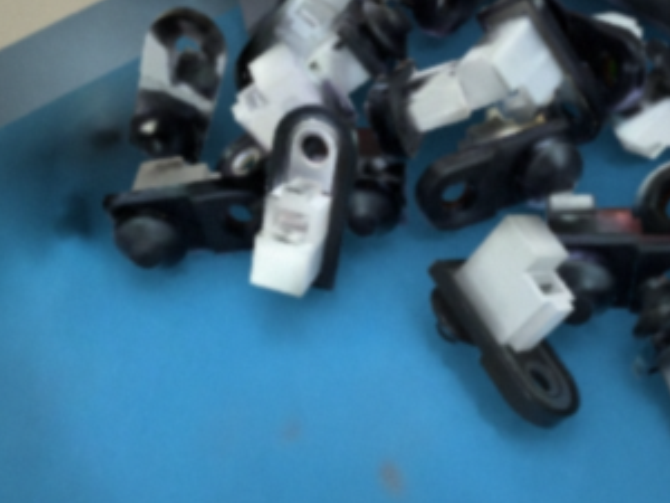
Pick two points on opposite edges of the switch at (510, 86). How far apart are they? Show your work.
True span ~ 2.8 cm
Opposite edges: (475, 104), (575, 54)
Span in the image = sqrt((575 - 475)**2 + (104 - 54)**2) = 112 px
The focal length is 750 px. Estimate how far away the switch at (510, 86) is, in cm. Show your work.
Depth = focal length * true span / span in the image = 750 * 2.8 / 112 = 18.8 cm
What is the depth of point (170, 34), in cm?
19.3
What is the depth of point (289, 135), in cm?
17.9
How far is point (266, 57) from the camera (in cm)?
19.5
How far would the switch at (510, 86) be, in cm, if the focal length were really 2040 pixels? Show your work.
Depth = focal length * true span / span in the image = 2040 * 2.8 / 112 = 51.0 cm
